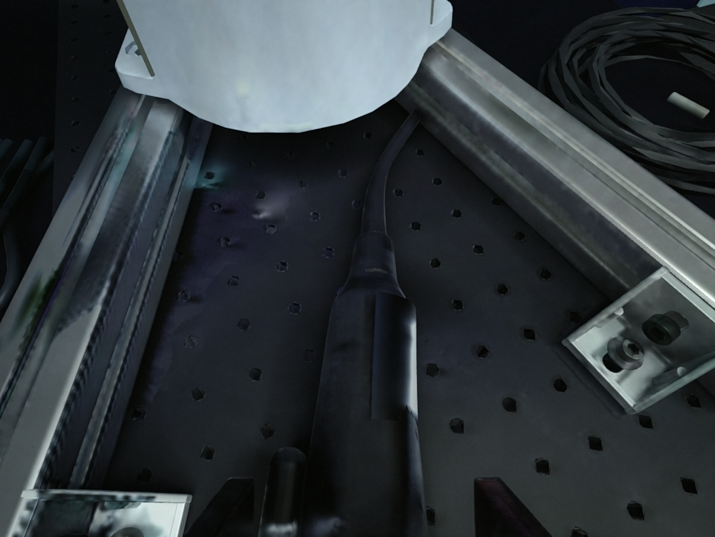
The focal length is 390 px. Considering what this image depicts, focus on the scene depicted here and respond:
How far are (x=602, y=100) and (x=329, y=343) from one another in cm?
24.7

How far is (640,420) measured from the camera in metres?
0.175

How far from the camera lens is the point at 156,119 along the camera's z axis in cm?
20.6

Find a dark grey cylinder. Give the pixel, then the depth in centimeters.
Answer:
(381, 444), 13.1 centimeters

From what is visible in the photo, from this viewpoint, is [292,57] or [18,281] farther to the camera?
[18,281]

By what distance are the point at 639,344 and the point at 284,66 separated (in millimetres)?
195

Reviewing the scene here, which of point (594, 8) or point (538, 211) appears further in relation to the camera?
point (594, 8)

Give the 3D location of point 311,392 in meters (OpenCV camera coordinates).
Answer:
(-0.020, 0.055, 0.175)

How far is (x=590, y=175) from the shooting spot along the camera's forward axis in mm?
186

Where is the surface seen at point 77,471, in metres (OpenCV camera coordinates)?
(-0.107, 0.078, 0.151)

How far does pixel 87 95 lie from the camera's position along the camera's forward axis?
27.6 cm

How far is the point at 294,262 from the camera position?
209mm

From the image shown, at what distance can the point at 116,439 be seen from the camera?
16.3cm

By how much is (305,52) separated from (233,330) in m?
0.128

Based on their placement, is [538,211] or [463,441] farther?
[538,211]

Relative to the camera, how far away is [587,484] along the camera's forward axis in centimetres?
15.7

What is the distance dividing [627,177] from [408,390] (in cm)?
14.5

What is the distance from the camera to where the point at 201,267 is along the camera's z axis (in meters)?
0.207
